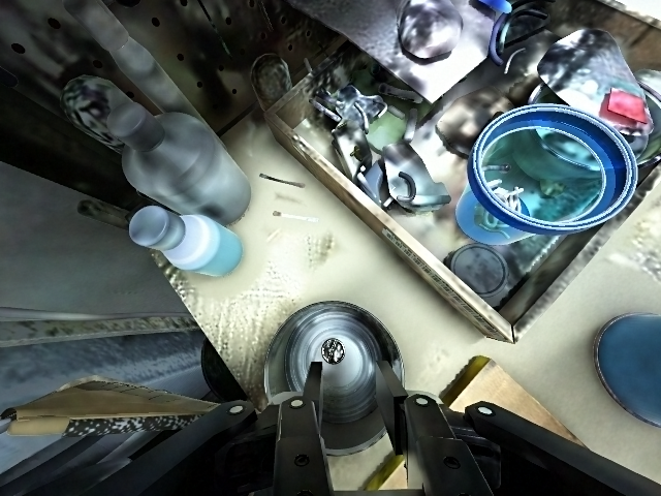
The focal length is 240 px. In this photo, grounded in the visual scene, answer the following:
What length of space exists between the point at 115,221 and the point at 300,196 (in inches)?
8.49

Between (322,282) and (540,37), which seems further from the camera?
(540,37)

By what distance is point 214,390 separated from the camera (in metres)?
0.62

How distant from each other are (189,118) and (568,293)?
288 mm

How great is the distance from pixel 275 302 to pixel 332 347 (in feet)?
0.19

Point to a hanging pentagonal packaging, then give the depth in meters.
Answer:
(57, 411), 0.085 meters

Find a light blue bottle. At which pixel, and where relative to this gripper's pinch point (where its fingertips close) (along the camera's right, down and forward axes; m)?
[222,244], offset (-0.088, -0.071, 0.048)

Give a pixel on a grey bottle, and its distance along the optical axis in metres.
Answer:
[211,179], 0.162 metres

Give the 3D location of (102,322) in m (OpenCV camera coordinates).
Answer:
(-0.370, 0.122, 0.393)

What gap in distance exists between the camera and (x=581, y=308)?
17.1 centimetres

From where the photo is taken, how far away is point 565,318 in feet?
0.56

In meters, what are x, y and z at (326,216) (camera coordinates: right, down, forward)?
(-0.003, -0.027, 0.210)

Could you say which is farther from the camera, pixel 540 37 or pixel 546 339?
pixel 540 37

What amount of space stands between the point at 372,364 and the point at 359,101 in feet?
0.67

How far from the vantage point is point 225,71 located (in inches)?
9.09

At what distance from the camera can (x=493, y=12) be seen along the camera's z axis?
178 mm

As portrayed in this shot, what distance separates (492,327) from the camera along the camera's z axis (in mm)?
148

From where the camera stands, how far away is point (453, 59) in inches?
6.81

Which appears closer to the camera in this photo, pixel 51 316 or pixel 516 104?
pixel 51 316

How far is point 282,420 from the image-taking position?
7.3 centimetres

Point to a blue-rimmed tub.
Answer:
(589,181)
